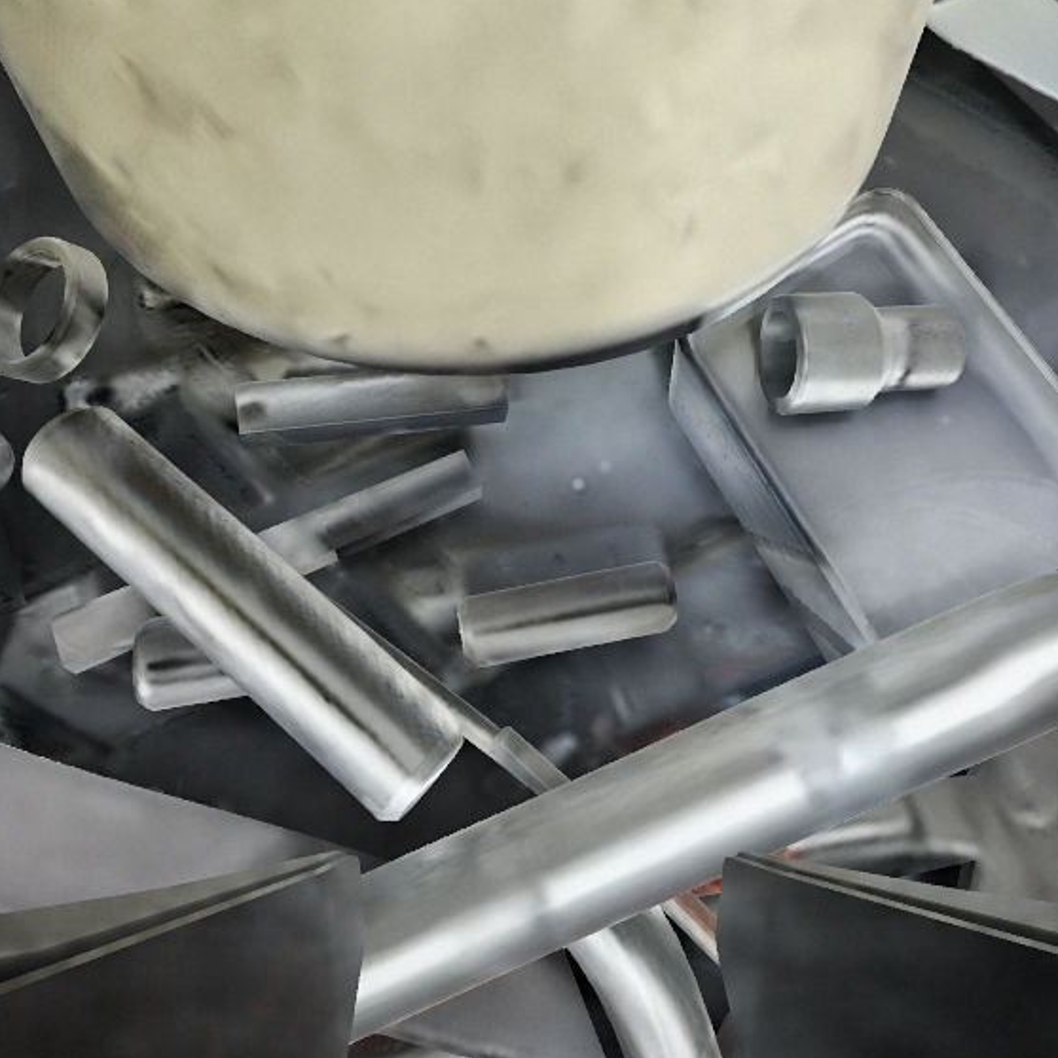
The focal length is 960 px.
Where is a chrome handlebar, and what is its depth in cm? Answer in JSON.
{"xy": [569, 880], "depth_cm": 14.5}
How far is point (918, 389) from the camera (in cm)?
23.1
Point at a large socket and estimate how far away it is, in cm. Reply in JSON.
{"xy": [867, 344], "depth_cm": 21.5}
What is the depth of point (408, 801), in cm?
15.8
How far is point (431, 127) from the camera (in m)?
0.150
